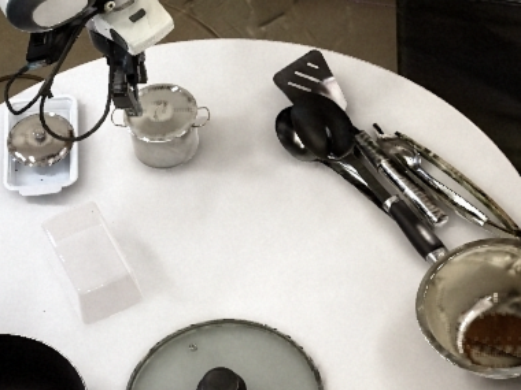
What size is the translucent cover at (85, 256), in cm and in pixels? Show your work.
Actual span ≈ 15.2 cm
Edge pixels: (62, 212), (117, 314)
Apparent span = √((117 - 62)² + (314 - 212)²) = 116 px
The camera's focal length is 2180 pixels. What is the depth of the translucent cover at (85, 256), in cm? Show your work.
Distance from the camera = focal length · actual span / apparent span = 2180 · 15.2 / 116 = 285.7 cm
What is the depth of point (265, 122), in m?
2.938
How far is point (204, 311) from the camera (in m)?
2.774
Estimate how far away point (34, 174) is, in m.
2.942
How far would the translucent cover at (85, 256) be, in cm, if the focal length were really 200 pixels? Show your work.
Distance from the camera = focal length · actual span / apparent span = 200 · 15.2 / 116 = 26.2 cm
